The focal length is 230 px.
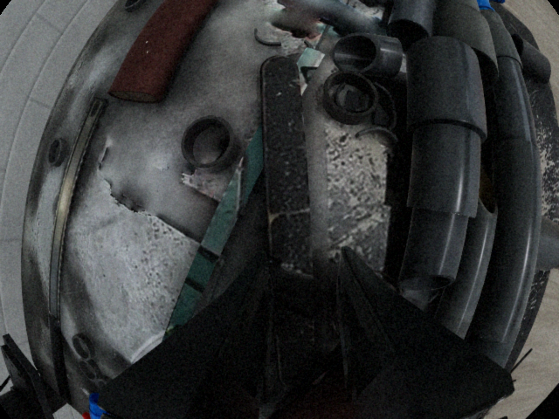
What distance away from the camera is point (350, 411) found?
0.088 metres

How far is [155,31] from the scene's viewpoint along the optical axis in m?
0.100

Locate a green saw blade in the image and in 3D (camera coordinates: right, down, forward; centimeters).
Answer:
(200, 274), at (-3.9, 3.2, 10.9)

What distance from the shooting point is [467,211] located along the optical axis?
72mm

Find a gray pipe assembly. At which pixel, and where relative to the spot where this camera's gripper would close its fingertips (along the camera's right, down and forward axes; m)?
[433,88], offset (0.054, -0.072, -0.025)

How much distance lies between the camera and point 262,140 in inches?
4.11

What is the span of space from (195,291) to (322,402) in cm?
8.7

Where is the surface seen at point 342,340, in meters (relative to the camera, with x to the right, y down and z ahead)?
(0.025, 0.051, 0.079)

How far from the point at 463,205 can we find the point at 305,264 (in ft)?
0.238

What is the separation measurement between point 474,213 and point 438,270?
0.028m

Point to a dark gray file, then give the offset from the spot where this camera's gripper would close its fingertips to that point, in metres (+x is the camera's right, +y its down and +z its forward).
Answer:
[281, 153], offset (-0.009, -0.048, 0.005)

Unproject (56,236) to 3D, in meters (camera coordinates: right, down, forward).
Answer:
(-0.166, 0.020, 0.118)

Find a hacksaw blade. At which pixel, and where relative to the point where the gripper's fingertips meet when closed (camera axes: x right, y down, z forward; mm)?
(94,118), offset (-138, -85, 19)

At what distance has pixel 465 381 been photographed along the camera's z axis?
2.4 cm

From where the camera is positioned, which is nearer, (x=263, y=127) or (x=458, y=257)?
(x=458, y=257)

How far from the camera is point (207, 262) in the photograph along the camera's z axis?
0.109 metres

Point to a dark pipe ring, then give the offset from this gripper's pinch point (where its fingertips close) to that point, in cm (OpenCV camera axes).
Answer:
(193, 127), offset (-5.2, -6.3, 0.7)

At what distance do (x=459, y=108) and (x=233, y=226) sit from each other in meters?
0.112

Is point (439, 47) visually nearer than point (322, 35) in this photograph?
Yes

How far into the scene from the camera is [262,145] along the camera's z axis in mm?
109

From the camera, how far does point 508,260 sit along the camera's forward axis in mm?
75

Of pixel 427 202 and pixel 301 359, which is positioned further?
pixel 301 359

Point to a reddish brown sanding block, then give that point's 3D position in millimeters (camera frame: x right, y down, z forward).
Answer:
(148, 54), at (-76, -89, 100)
